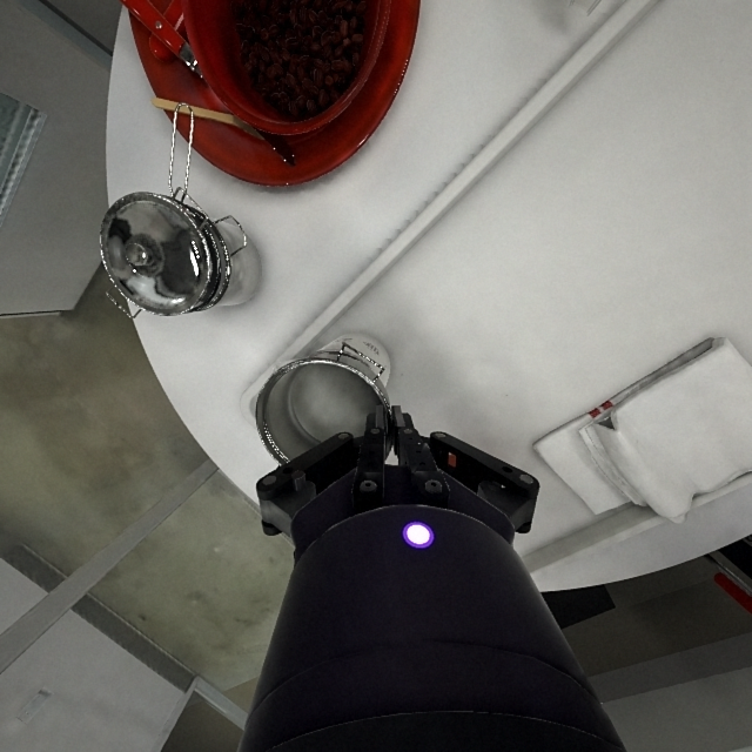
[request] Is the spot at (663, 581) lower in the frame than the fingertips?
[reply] yes
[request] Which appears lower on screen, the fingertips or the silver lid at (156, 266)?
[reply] the fingertips
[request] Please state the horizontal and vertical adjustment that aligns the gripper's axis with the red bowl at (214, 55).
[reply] left by 14.4cm, up by 27.8cm
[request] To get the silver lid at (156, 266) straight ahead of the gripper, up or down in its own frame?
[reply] up
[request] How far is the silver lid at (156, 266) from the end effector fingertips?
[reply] 23.0cm
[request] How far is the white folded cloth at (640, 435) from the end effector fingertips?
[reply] 29.5cm
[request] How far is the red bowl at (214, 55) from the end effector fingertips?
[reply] 33.1cm
